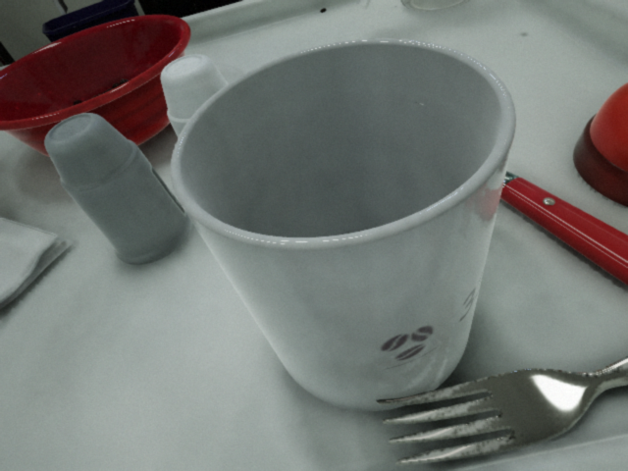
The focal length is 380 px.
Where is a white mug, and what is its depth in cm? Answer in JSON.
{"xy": [335, 248], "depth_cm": 6.4}
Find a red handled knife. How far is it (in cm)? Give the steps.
Position in the image: (594, 235)
Edges: (559, 239), (580, 209)
Size in the image = sqrt((580 - 559)**2 + (239 - 209)**2) = 37 px
True size ~ 1.6 cm
Depth = focal length * true size / size in the image = 380 * 1.6 / 37 = 16.4 cm
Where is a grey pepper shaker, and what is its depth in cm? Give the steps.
Position in the image: (117, 169)
Edges: (84, 211), (149, 161)
Size in the image = sqrt((149 - 84)**2 + (211 - 161)**2) = 82 px
True size ~ 3.8 cm
Depth = focal length * true size / size in the image = 380 * 3.8 / 82 = 17.6 cm
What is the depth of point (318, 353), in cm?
10.0
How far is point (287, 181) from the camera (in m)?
0.143
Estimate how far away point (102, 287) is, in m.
0.199
